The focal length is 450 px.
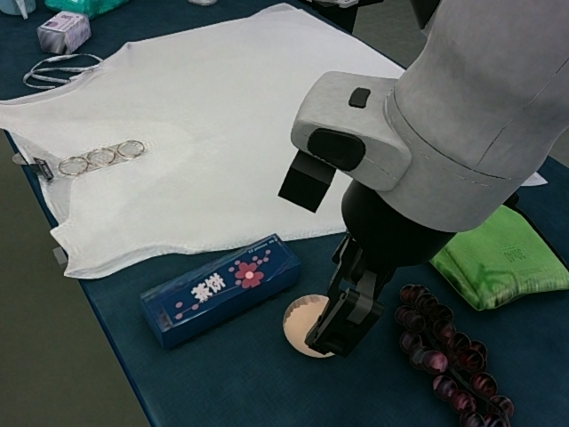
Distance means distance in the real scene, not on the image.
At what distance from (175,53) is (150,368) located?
59.6 centimetres

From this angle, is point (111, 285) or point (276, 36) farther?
point (276, 36)

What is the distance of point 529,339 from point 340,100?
1.234ft

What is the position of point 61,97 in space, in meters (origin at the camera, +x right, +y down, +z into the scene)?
(-0.338, -0.176, 0.679)

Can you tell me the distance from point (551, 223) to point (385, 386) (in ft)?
1.19

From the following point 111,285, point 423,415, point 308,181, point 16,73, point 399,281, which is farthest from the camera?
point 16,73

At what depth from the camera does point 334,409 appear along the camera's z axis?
0.40m

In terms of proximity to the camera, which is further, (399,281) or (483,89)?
(399,281)

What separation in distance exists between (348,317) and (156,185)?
1.198 ft

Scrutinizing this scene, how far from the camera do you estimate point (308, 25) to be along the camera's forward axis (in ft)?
3.17

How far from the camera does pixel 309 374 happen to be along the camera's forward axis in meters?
0.42

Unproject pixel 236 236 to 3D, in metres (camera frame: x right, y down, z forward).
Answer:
(-0.056, 0.027, 0.528)

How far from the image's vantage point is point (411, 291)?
0.48 metres

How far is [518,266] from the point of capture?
20.29 inches

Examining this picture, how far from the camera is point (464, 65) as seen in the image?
0.642 ft

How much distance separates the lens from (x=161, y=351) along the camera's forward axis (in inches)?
16.57

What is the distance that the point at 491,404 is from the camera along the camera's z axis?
40.2 cm

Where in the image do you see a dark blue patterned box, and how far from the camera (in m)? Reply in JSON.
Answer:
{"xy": [218, 291], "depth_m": 0.434}
